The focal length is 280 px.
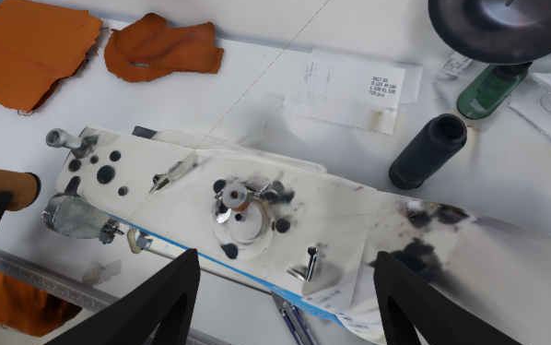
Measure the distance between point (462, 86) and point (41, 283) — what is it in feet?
2.491

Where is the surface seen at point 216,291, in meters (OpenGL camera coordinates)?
(-0.087, -0.173, -0.432)

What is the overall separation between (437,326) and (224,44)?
22.38 inches

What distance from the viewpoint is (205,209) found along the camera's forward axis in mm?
235

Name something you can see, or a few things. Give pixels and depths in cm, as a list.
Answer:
- white paper sheets [356,95]: 46.9 cm
- dark thread cone [445,130]: 25.6 cm
- orange fabric [199,39]: 53.2 cm

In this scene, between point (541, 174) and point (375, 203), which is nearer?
point (375, 203)

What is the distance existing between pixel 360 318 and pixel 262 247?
8.4 centimetres

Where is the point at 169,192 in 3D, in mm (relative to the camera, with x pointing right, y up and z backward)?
(-89, -16, -244)

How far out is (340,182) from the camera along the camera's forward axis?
0.228 metres

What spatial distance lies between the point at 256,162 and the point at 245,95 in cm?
29.1

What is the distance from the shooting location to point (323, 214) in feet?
0.724

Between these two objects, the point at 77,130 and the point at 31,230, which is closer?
the point at 31,230

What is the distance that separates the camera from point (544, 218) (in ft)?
1.253

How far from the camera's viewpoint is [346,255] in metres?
0.208

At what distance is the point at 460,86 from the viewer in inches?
17.51

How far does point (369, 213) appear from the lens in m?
0.216

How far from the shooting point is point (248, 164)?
0.248 metres

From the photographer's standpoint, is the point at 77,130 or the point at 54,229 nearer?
the point at 54,229
